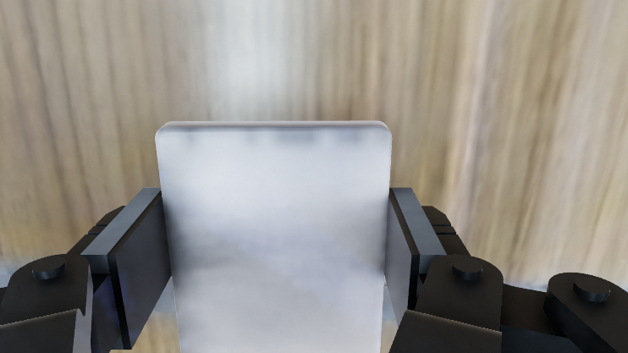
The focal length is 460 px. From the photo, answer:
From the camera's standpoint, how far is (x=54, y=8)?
15.8 cm

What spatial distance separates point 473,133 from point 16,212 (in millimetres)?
182

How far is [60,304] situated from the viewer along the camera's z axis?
0.233ft

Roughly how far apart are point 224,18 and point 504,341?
0.431 ft

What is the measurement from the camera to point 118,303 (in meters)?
0.09

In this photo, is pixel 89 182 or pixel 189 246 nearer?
pixel 189 246

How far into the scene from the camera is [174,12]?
0.16m

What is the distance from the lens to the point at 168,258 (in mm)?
118

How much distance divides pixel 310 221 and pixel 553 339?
59 millimetres

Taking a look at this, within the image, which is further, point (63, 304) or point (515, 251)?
point (515, 251)

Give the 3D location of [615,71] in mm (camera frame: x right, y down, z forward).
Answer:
(106, -37, 161)

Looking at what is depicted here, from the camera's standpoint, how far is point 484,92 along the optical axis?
16.5 centimetres

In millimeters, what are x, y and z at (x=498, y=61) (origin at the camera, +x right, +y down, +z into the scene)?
(65, -40, 161)

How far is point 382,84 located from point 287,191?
0.236 feet

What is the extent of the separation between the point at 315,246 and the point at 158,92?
0.297 ft

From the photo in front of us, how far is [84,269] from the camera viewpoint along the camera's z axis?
8.0 cm

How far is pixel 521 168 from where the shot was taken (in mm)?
175

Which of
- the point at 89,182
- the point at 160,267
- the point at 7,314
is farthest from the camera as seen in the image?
the point at 89,182

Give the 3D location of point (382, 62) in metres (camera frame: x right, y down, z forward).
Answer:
(0.024, -0.040, 0.162)

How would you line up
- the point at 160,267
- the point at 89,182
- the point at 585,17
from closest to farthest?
the point at 160,267 < the point at 585,17 < the point at 89,182

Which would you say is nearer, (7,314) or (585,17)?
(7,314)

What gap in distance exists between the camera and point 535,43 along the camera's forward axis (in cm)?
15.9

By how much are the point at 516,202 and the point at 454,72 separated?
2.30 inches
